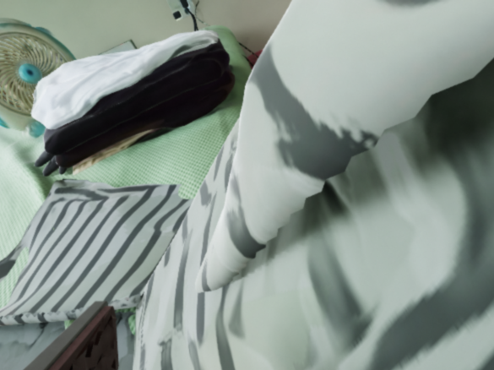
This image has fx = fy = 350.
**Question:** Horizontal alignment with the surface at (214, 186) requires moving which way, left or right?
**Answer:** left

**Question:** What is the fingertip distance to the surface at (30, 329)? Round it.
**Answer:** 33 cm

**Question:** Would the gripper have to move left or right to meet the surface at (95, 285)?
**Answer:** left

**Question:** How far forward, along the gripper's axis, is the surface at (214, 186) from the tips of the jaws? Round it.
**Answer:** 13 cm

